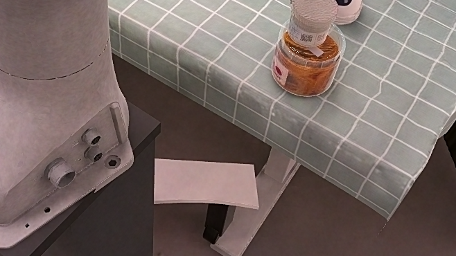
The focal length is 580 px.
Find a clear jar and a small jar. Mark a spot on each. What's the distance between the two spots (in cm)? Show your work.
Clear jar: pixel (297, 85), depth ≈ 71.0 cm
Small jar: pixel (317, 34), depth ≈ 67.3 cm
Difference in the image plane ≈ 6.3 cm
Depth difference = 71.0 − 67.3 = 3.7 cm
Straight-line distance = √(difference in the image plane² + depth difference²) = √(6.3² + 3.7²) = 7.3 cm
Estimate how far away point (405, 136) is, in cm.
71.1
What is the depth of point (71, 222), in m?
0.576
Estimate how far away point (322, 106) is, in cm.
72.2
